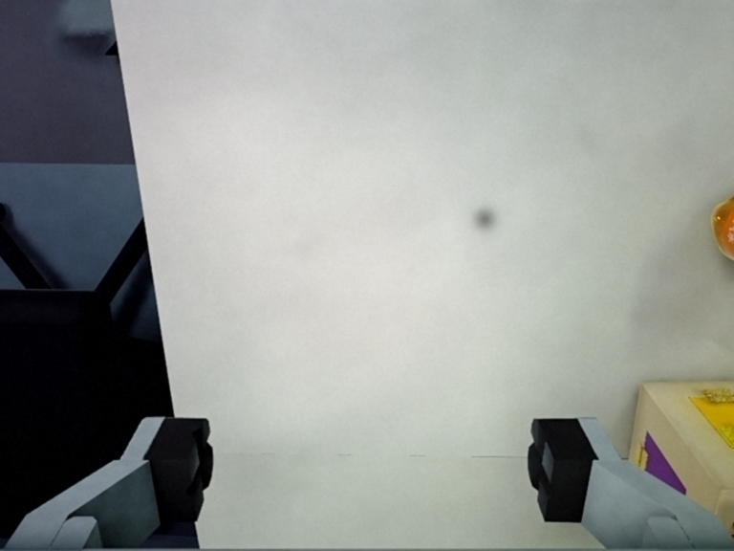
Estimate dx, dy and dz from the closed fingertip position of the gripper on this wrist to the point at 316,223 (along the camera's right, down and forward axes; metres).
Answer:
(-0.040, -0.081, 0.325)

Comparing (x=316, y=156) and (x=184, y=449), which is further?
(x=316, y=156)

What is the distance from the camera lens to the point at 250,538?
0.596m

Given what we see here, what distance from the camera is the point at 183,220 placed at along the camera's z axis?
0.475 metres

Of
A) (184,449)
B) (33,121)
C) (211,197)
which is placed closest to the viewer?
(184,449)

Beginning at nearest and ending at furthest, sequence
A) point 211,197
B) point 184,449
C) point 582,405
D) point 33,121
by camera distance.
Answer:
1. point 184,449
2. point 211,197
3. point 582,405
4. point 33,121

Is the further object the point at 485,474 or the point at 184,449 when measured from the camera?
the point at 485,474

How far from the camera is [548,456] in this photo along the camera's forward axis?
0.133m

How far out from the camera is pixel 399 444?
0.551m

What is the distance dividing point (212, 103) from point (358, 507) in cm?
38.8

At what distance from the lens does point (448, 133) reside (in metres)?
0.446

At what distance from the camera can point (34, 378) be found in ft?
2.982

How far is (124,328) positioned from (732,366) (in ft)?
4.015

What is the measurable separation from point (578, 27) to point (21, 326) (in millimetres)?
830

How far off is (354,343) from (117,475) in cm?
39.2

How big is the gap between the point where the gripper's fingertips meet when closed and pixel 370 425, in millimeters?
405

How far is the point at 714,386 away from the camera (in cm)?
51.0

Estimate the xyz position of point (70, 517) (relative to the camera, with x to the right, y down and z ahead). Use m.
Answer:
(-0.055, 0.045, 0.113)

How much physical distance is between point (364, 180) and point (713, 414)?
0.328 metres

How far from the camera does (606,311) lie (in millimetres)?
497

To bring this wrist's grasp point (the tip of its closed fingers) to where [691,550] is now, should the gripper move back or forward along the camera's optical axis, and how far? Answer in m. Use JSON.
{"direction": "back", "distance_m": 0.052}

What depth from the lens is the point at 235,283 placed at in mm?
495

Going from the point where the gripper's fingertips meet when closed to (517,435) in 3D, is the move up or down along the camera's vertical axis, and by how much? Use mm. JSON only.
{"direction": "down", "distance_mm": 104}

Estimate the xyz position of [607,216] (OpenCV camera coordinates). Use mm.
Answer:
(185, -45, 467)

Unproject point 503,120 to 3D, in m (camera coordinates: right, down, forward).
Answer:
(0.099, -0.113, 0.441)

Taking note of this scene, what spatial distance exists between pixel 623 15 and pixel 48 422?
0.942 meters

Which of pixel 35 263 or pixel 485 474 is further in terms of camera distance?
pixel 35 263
